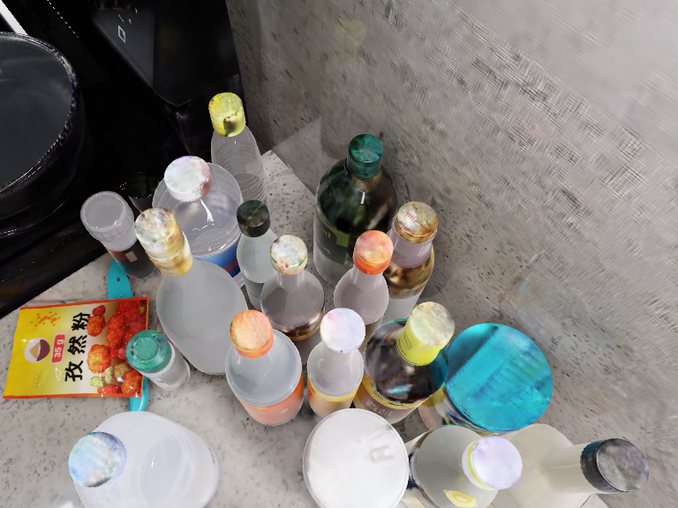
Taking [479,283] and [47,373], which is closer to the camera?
[479,283]

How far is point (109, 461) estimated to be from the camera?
312 millimetres

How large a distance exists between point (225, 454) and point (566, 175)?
43.4 cm

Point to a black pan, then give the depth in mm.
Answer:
[19,87], 571 mm

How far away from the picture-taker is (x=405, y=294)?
0.52 m

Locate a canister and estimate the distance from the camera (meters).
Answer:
(349, 460), 0.429 meters

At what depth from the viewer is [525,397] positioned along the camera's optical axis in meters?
0.45

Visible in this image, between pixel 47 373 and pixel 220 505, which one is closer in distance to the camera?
pixel 220 505

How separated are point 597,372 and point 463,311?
14.9 centimetres

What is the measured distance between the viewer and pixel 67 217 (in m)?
0.61

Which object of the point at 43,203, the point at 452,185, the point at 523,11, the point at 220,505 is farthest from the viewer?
the point at 43,203

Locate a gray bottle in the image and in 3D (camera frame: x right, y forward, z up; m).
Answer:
(185, 300), at (-0.129, 0.427, -0.039)

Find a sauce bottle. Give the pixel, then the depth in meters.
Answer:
[273, 399], 0.436 meters

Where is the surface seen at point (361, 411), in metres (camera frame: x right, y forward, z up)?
(0.019, 0.446, -0.135)

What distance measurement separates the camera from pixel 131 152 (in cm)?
64.5

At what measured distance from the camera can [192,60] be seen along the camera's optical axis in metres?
0.51

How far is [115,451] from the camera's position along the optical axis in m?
0.31

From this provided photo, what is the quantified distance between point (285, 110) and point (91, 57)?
30.8 centimetres

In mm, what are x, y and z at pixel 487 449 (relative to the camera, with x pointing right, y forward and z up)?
(92, 330, -122)

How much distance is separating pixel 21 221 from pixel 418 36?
0.51m

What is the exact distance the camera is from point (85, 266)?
0.64m
